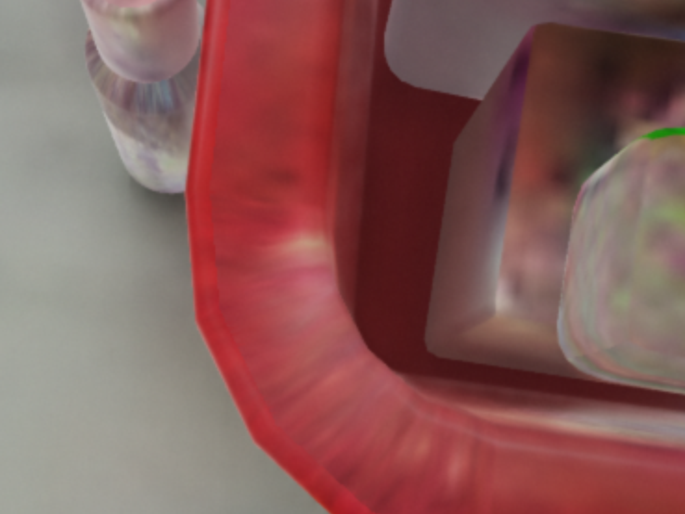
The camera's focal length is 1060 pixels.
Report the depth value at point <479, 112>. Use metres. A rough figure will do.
Approximately 0.18 metres.
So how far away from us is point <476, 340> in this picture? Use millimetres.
Point <476, 340> sits about 161 millimetres away.
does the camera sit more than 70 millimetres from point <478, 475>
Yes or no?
Yes.
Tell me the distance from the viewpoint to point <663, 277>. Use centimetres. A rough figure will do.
12 centimetres.
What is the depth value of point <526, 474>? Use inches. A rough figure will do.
Somewhere near 5 inches.
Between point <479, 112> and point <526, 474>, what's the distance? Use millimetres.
Just about 77 millimetres.
